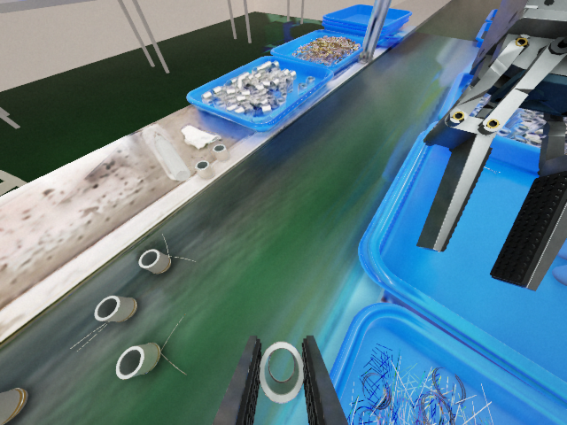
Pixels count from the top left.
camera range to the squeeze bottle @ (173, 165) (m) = 0.31
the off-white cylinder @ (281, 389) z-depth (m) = 0.10
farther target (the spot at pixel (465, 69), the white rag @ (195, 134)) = spot at pixel (465, 69)
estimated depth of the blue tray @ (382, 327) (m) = 0.19
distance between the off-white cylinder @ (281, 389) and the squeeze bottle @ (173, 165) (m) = 0.35
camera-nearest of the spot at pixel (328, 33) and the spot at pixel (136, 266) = spot at pixel (136, 266)
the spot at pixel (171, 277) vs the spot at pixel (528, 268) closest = spot at pixel (528, 268)
